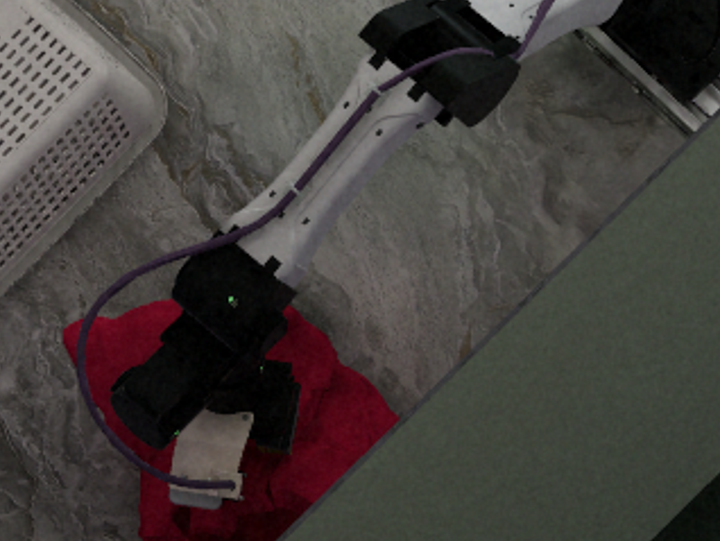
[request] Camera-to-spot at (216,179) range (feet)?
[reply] 15.2
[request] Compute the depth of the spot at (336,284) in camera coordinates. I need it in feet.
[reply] 15.1
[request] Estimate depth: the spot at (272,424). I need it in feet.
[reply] 14.4
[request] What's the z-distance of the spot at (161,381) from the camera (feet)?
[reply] 14.0
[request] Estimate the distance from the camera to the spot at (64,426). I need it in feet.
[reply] 15.0
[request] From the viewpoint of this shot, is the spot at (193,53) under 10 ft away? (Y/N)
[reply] N
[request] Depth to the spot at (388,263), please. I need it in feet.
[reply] 15.1
